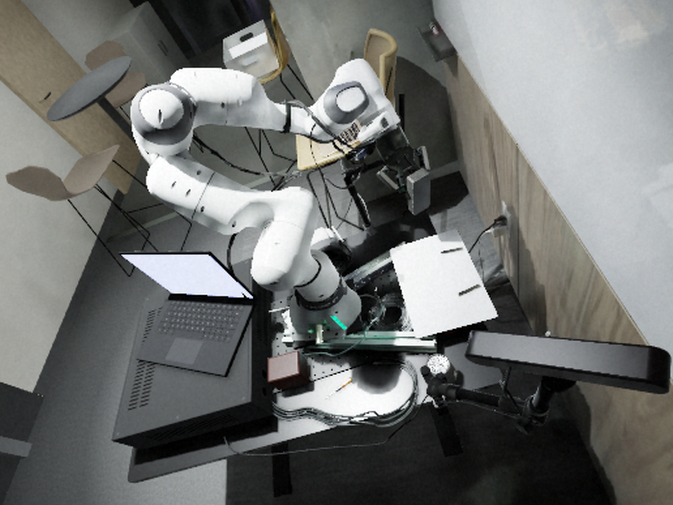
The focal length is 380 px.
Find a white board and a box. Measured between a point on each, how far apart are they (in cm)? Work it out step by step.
White board: pixel (450, 270), depth ≈ 103.7 cm
Box: pixel (284, 366), depth ≈ 103.0 cm
Offset in the image plane ≈ 51.4 cm
Depth offset = 103.7 - 103.0 = 0.7 cm
Distance = √(offset in the image plane² + depth offset²) = √(51.4² + 0.7²) = 51.4 cm
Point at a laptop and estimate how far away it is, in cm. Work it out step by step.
Pixel: (210, 334)
Edges: (187, 250), (190, 370)
Apparent size = √((190 - 187)² + (370 - 250)²) = 120 px
Actual size ≈ 33.7 cm
Depth = focal length · actual size / apparent size = 380 · 33.7 / 120 = 106.7 cm
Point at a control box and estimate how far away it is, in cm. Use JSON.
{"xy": [153, 392], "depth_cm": 108.4}
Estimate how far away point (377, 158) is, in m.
2.224
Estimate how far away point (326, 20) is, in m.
1.652
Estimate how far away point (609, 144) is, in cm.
62.3
